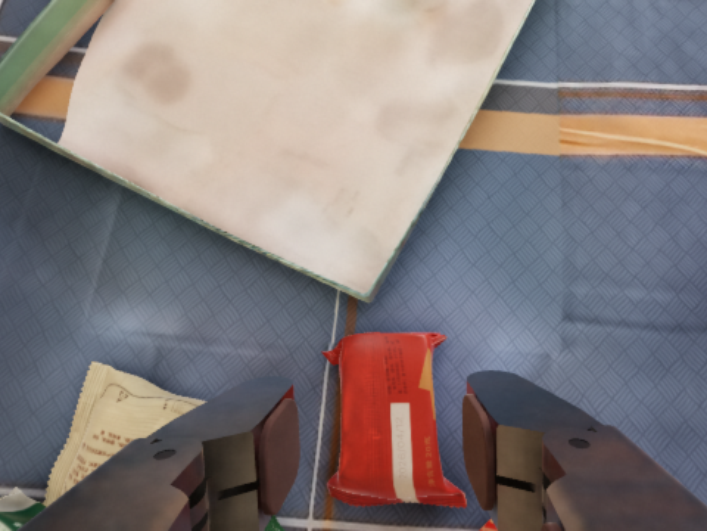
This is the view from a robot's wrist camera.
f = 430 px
Tell me how far into the scene the red snack pack at pixel x=407, y=468 sits, measured from the camera.
18.2 cm

Figure out whether the point at x=296, y=217 or the point at x=196, y=428 is nearer the camera.
The point at x=196, y=428

Work out how far the red snack pack at pixel x=407, y=468 is from the point at x=264, y=68.
23.1 cm

Please report the distance between the lens and the point at x=368, y=232.
23.1 cm

dist the point at x=368, y=232 to the point at x=161, y=471?
15.1 cm

